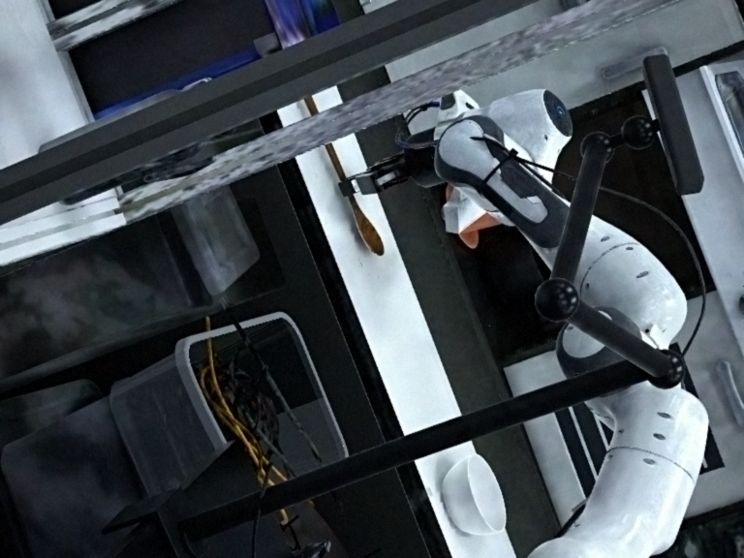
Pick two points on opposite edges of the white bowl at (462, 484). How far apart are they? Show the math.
Actual size ≈ 10.8 cm
Edges: (460, 460), (485, 534)
Size in the image = √((485 - 460)² + (534 - 460)²) = 78 px
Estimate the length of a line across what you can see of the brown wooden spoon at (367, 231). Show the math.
Actual size ≈ 9.7 cm
Edges: (347, 195), (381, 255)
Size in the image = √((381 - 347)² + (255 - 195)²) = 69 px
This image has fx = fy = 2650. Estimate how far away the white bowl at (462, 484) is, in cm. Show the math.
Depth = focal length × actual size / size in the image = 2650 × 10.8 / 78 = 366.9 cm
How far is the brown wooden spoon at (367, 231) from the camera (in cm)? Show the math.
Depth = focal length × actual size / size in the image = 2650 × 9.7 / 69 = 372.5 cm
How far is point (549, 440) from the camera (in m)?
3.796
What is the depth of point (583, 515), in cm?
306.0
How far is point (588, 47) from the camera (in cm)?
370.1
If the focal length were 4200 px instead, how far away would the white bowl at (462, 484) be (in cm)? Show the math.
Depth = focal length × actual size / size in the image = 4200 × 10.8 / 78 = 581.5 cm
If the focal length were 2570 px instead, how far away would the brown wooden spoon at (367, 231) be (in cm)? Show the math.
Depth = focal length × actual size / size in the image = 2570 × 9.7 / 69 = 361.3 cm
